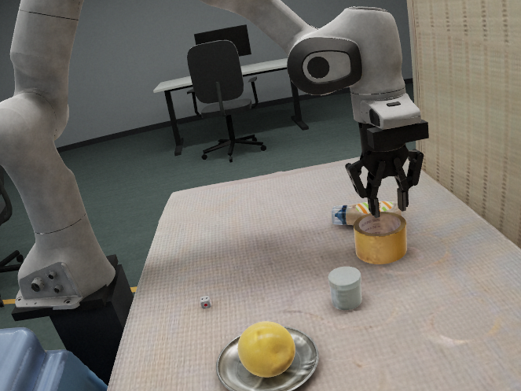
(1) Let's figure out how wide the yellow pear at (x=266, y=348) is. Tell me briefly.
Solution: The real width of the yellow pear at (x=266, y=348) is roughly 70 mm.
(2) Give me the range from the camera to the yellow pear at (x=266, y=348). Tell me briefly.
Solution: Relative to the camera, the yellow pear at (x=266, y=348) sits at a depth of 498 mm.
